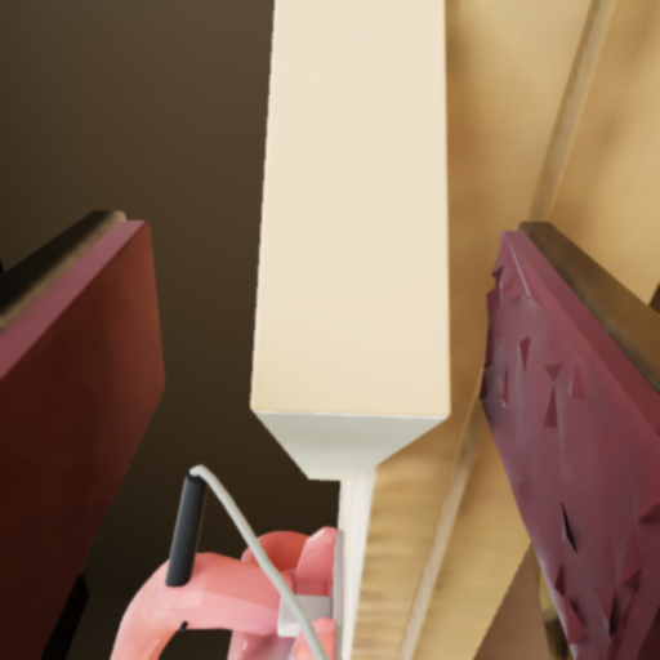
fingertips—the grey planer cord distance?
a. 6.1 inches
b. 12.8 inches
c. 18.5 inches
d. 8.8 inches
d.
How distant is pixel (589, 187) from the gripper fingertips?
a. 2.4 inches
b. 1.2 inches
c. 1.7 inches
c.
Should the end effector go left or right so it's aligned with pixel (456, 8)?
a. left
b. right
b.
Operator question: how far should I jog the arm left/right and up/down to center on pixel (370, 498)?
a. right by 0.4 inches, down by 3.2 inches
b. right by 0.4 inches, up by 3.2 inches
a.
How far does pixel (370, 498) lie from the point of view of this shot?
a. 6.7 inches
b. 1.2 inches
c. 3.8 inches
d. 2.1 inches
a.
Vertically, in the tool's frame, how far is it from the tool tip's line to pixel (456, 8)?
a. up by 1.3 inches
b. down by 1.3 inches
a.
